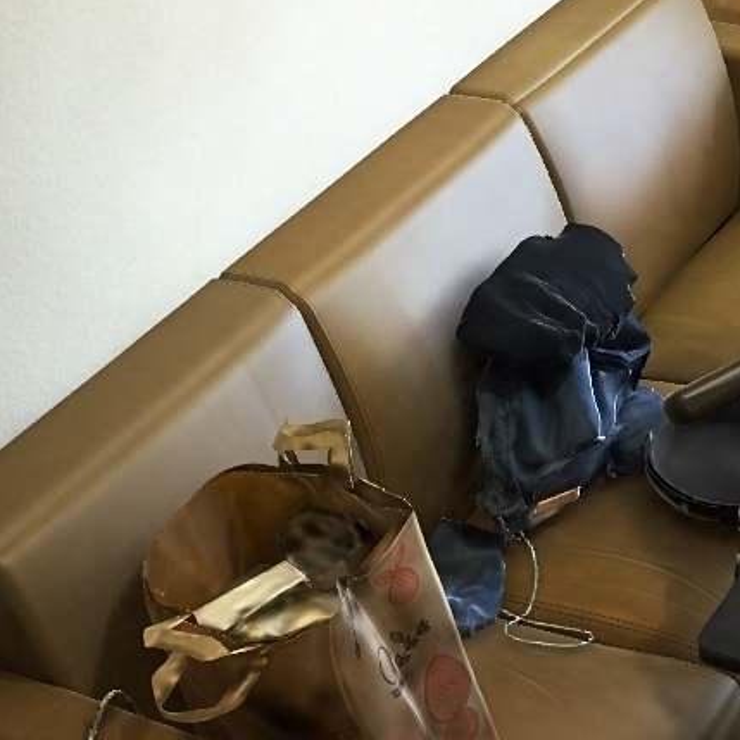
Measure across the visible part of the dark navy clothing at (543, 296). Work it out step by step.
Physical size ≈ 17.6 cm
Edge pixels: (505, 258), (593, 346)
Apparent size = sqrt((593 - 505)^2 + (346 - 258)^2) = 124 px
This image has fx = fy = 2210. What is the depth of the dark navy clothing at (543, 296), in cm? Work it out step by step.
Depth = focal length * physical size / apparent size = 2210 * 17.6 / 124 = 313.7 cm
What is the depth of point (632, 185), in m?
3.396
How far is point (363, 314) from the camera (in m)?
2.863
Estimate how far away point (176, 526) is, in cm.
247.0
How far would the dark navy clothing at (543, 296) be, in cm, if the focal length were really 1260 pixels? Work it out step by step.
Depth = focal length * physical size / apparent size = 1260 * 17.6 / 124 = 178.8 cm
